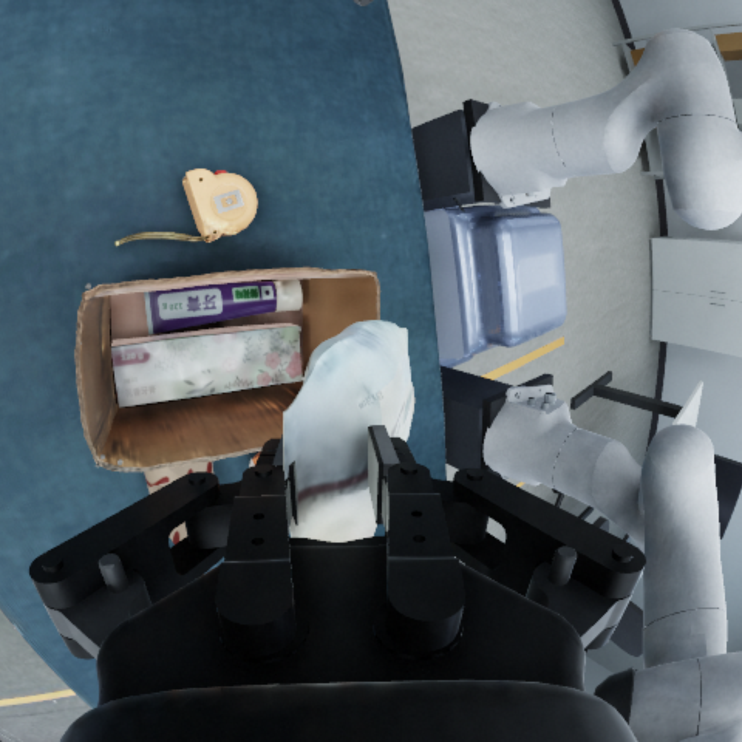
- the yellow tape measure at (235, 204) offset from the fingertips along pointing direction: 0.260m.
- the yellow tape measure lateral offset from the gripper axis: 0.096m left.
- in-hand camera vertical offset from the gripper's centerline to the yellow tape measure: 0.142m up.
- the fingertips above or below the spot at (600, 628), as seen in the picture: Above.
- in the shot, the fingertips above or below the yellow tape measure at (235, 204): Below.
